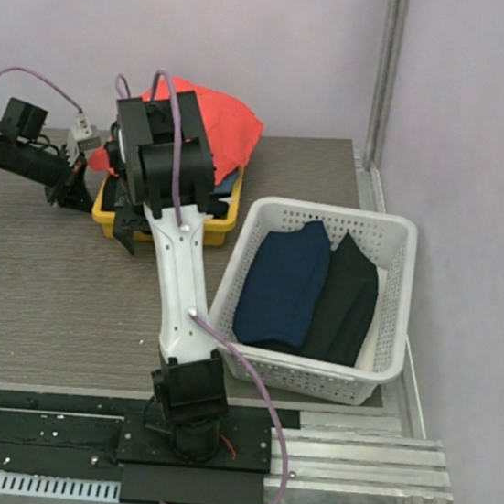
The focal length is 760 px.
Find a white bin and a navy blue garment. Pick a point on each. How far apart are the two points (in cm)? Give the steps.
White bin: pixel (402, 274), depth ≈ 111.2 cm
Navy blue garment: pixel (283, 281), depth ≈ 115.0 cm
Offset in the image plane ≈ 17.0 cm
Depth offset = 115.0 - 111.2 = 3.8 cm
Straight-line distance = √(offset in the image plane² + depth offset²) = √(17.0² + 3.8²) = 17.4 cm
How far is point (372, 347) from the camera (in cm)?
109.4
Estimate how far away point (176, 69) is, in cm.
153.7
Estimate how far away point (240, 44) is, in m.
1.489
